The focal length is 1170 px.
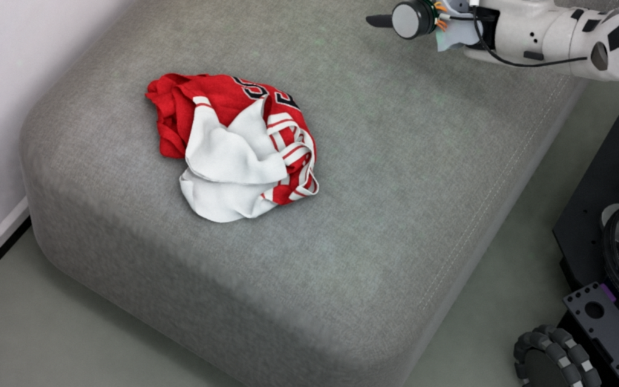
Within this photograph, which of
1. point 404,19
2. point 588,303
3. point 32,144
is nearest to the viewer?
point 404,19

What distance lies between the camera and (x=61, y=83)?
1.476m

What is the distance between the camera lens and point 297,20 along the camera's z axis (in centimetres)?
149.1

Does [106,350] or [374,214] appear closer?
[374,214]

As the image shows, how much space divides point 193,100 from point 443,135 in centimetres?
30.9

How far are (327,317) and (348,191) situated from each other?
0.497 feet

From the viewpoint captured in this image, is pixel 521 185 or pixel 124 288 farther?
pixel 521 185

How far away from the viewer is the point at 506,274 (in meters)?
1.783

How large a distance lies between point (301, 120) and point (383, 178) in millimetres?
119

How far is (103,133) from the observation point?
1391mm

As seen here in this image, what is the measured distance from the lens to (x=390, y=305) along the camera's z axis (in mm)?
1331

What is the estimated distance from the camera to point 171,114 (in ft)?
4.478

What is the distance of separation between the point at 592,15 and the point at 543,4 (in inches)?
2.21

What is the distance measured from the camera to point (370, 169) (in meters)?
1.384

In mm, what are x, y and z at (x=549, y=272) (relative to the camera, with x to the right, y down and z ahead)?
(367, 121, 1793)

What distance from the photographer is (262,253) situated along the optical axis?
1327 mm

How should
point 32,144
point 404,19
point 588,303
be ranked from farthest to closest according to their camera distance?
point 588,303
point 32,144
point 404,19

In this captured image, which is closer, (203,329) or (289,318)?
(289,318)

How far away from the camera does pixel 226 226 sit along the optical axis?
4.384ft

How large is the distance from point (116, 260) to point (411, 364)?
0.394 metres

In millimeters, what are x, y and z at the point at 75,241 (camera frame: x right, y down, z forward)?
(-297, 61, 1484)

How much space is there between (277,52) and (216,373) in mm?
479

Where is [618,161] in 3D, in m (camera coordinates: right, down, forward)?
(0.461, -0.047, 1.748)
